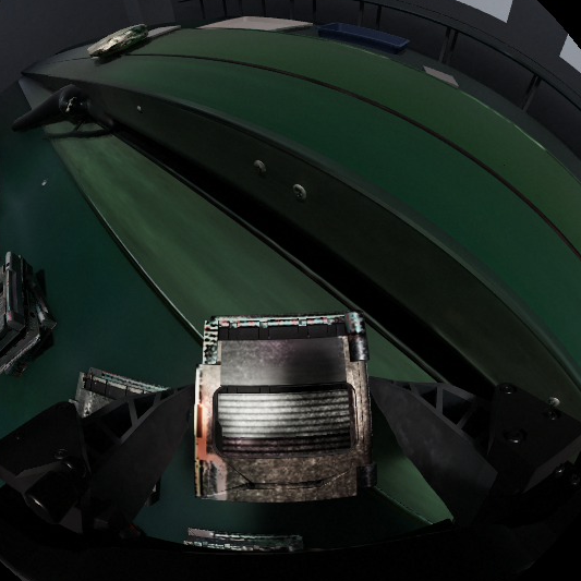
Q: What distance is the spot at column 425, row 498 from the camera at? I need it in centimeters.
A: 13.2
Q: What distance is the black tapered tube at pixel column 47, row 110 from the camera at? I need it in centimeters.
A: 30.2
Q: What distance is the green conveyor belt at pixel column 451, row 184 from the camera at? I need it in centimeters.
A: 12.5
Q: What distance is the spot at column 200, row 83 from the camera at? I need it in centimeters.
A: 17.6
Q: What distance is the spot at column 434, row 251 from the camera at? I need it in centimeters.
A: 11.1
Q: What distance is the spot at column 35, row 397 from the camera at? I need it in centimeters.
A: 14.3
